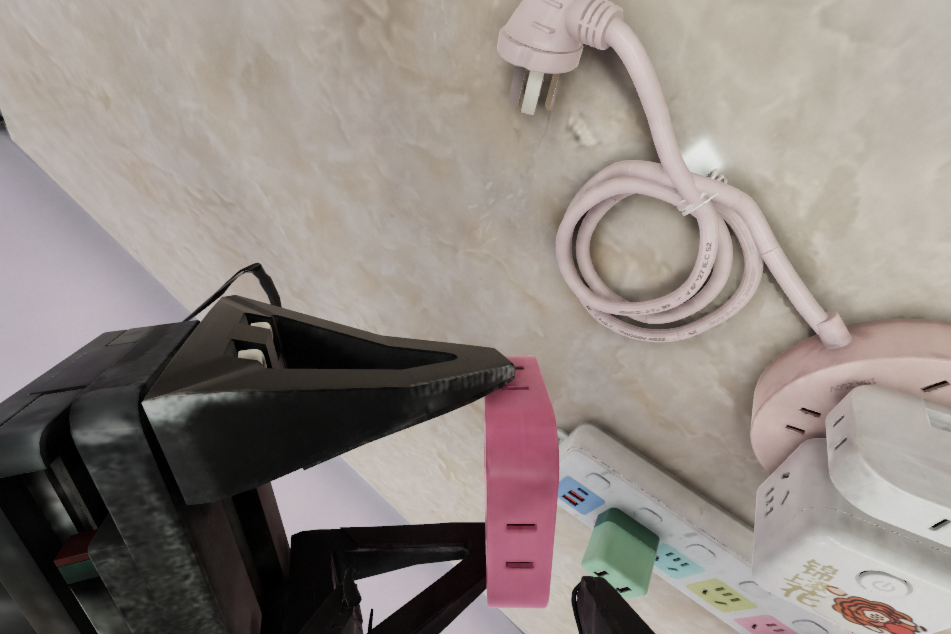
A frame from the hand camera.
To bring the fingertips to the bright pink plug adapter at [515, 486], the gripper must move 1.0 centimetres to the right, 2.3 centimetres up and 1.2 centimetres forward.
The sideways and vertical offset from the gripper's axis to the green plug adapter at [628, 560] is 11.2 centimetres to the right and 14.8 centimetres down.
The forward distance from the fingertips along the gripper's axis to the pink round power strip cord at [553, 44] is 12.7 centimetres.
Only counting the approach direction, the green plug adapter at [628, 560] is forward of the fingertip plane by 14.4 centimetres.
